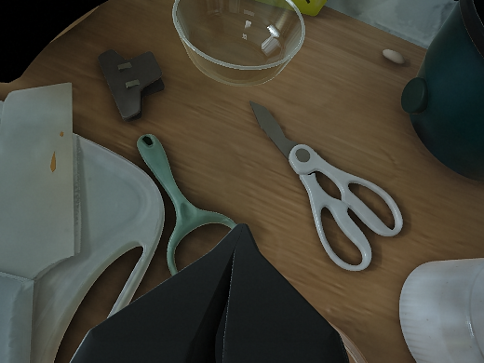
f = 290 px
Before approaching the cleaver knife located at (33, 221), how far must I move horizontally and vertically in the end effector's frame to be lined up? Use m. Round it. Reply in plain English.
To line the gripper up with the cleaver knife located at (33, 221) in its own frame, it should move 0.15 meters to the left and 0.04 meters down.
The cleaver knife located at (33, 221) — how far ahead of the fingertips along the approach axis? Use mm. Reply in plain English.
The gripper's remaining advance to be level with the cleaver knife located at (33, 221) is 63 millimeters.
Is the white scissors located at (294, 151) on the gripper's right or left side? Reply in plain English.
To line up with the white scissors located at (294, 151), the gripper must shift right.
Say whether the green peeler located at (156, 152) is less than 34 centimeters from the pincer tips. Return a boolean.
true
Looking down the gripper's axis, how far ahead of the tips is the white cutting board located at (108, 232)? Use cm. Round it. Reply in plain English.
The axial distance from the jaws to the white cutting board located at (108, 232) is 7 centimeters.
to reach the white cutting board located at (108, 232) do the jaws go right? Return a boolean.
false
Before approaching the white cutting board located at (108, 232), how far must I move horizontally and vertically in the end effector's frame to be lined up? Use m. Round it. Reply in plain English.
The sideways and vertical offset from the gripper's axis to the white cutting board located at (108, 232) is 0.10 meters to the left and 0.05 meters down.
